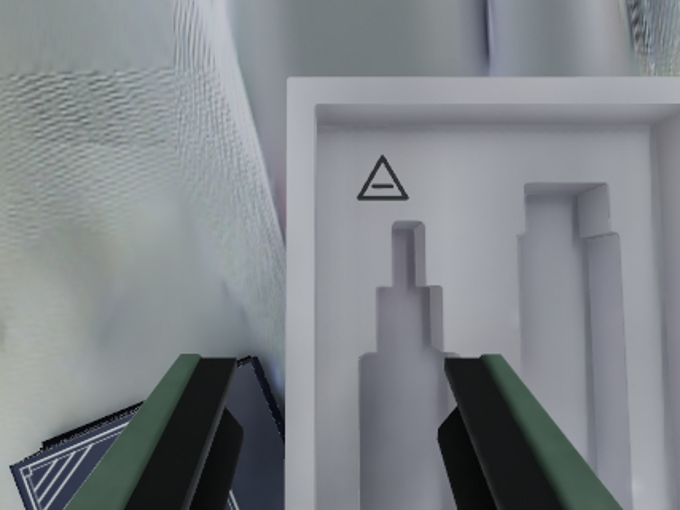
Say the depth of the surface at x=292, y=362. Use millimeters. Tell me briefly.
The depth is 131 mm.
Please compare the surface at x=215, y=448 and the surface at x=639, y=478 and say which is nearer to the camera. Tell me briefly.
The surface at x=215, y=448 is the nearer one.
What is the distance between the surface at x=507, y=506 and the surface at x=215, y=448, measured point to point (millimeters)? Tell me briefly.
Straight line: 54 mm.
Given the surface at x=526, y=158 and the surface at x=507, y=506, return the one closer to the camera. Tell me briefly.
Going with the surface at x=507, y=506.
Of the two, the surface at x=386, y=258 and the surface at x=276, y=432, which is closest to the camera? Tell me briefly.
The surface at x=386, y=258.
